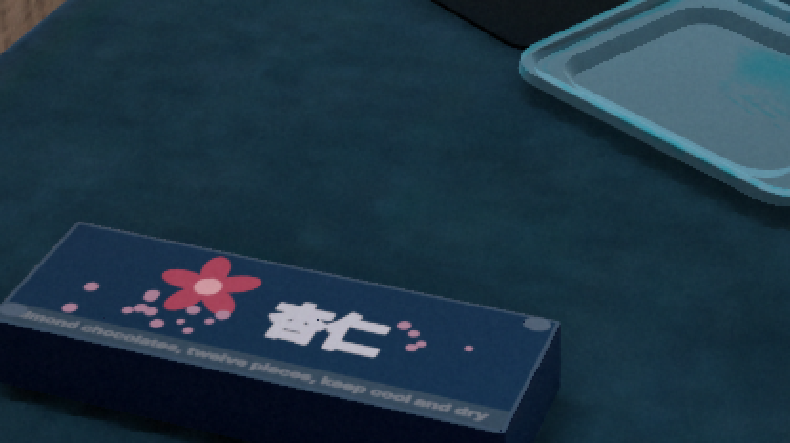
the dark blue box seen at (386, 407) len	16.5 cm
